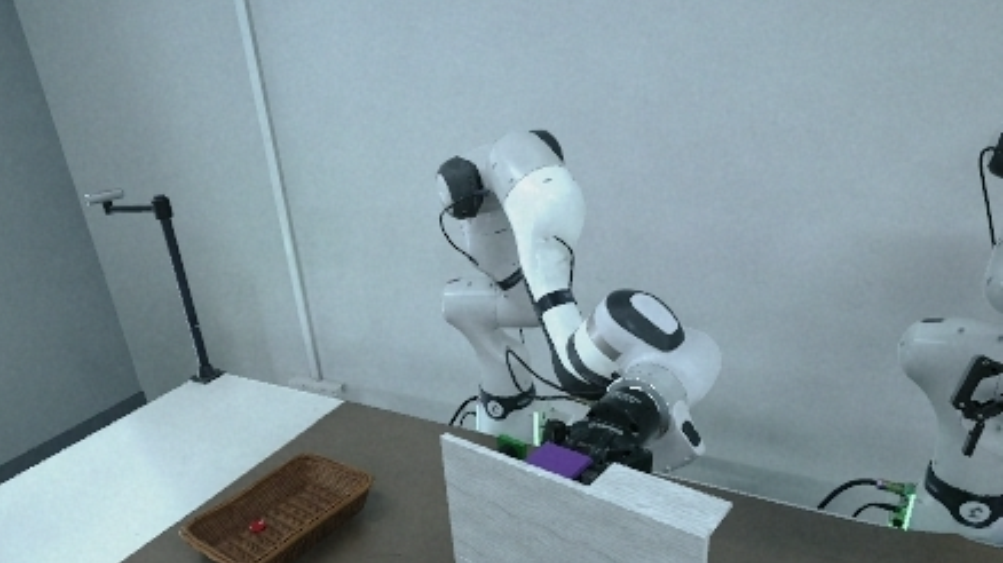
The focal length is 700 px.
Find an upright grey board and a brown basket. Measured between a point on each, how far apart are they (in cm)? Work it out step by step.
Upright grey board: pixel (543, 529), depth ≈ 71.5 cm
Brown basket: pixel (321, 486), depth ≈ 129.3 cm
Offset across the image ≈ 31.1 cm
Depth offset = 129.3 - 71.5 = 57.8 cm
Straight-line distance = √(offset across the image² + depth offset²) = √(31.1² + 57.8²) = 65.6 cm
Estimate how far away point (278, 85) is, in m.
2.120
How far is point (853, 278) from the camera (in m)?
1.467
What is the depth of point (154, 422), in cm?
164.0
